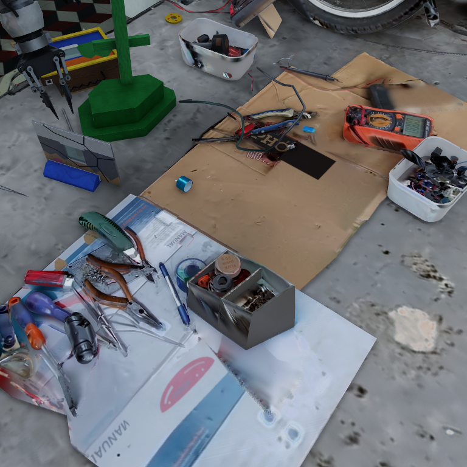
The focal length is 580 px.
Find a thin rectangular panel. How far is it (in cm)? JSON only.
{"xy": [84, 158], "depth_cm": 109.5}
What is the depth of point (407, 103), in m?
1.330
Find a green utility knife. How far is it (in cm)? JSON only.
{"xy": [96, 218], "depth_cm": 104.9}
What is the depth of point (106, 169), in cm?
110.0
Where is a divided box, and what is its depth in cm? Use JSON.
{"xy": [239, 323], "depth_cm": 87.1}
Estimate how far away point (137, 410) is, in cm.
84.6
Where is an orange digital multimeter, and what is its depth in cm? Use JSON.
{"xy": [408, 132], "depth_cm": 118.9}
